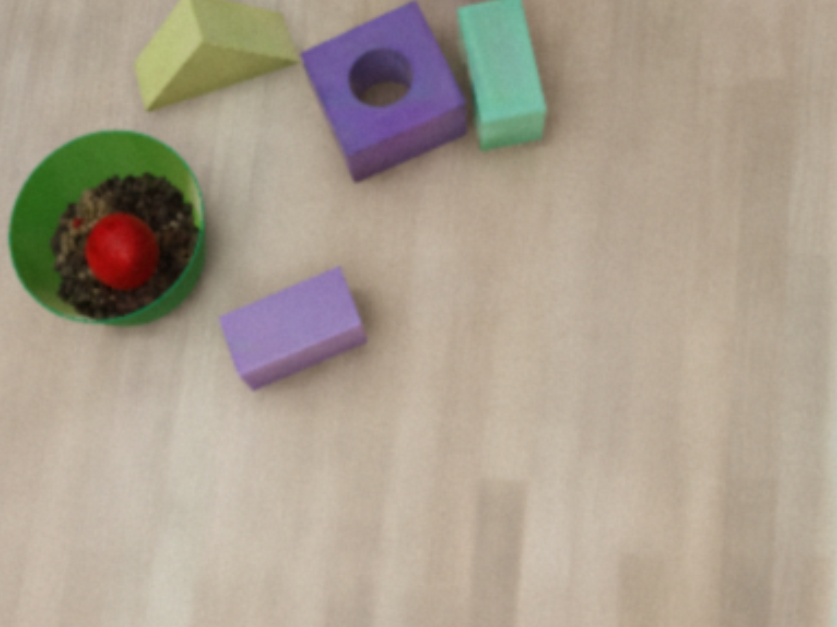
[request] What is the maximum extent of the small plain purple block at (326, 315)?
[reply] Roughly 0.075 m at its longest.
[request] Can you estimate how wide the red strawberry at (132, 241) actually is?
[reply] 0.044 m wide.
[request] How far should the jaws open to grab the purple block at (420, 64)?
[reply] Probably around 0.077 m.
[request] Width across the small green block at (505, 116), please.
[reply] Roughly 0.039 m.
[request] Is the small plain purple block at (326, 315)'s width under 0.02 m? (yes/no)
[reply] no
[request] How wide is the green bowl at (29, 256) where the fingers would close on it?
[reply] 0.117 m
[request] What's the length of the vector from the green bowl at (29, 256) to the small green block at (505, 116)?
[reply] Roughly 0.294 m in a straight line.
